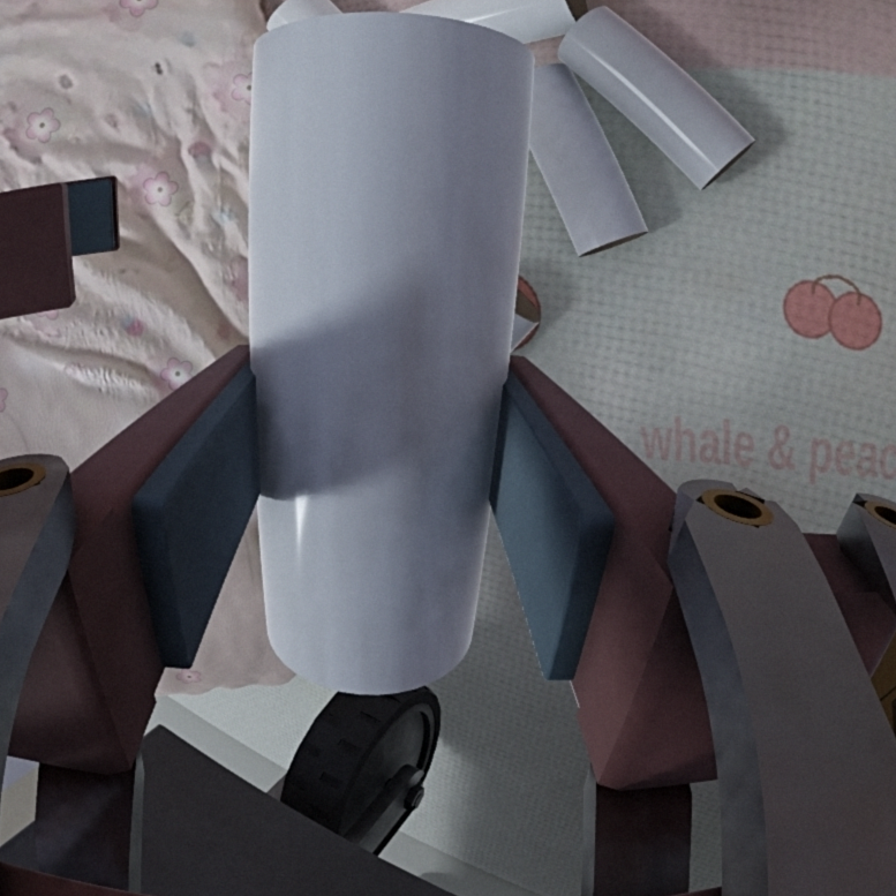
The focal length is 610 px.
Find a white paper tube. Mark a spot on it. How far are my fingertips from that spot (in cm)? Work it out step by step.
Where the fingertips would meet: pixel (378, 406), depth ≈ 10.7 cm
White paper tube: pixel (389, 98), depth ≈ 5.9 cm
Forward = object depth - fingertip depth = 5.9 - 10.7 = -4.8 cm
Right of the fingertips ≈ 0.2 cm
Down from the fingertips ≈ -2.8 cm
Total distance = √(forward² + right² + down²) = √((-4.8)² + 0.2² + (-2.8)²) = 5.6 cm
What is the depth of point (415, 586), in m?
0.093
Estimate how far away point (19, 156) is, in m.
0.307
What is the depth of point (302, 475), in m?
0.085
